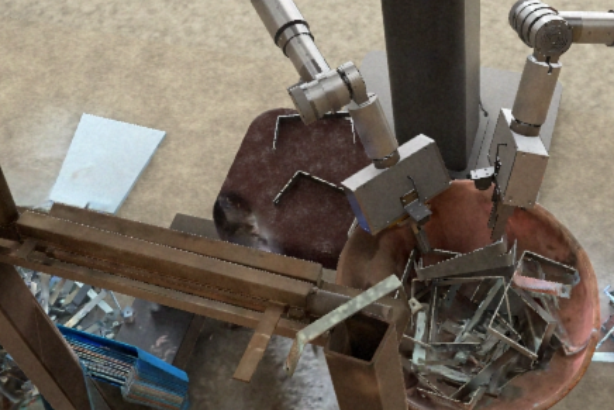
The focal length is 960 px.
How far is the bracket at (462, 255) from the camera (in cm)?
146.9
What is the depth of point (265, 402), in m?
1.918
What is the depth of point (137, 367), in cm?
168.4
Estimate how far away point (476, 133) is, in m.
2.195
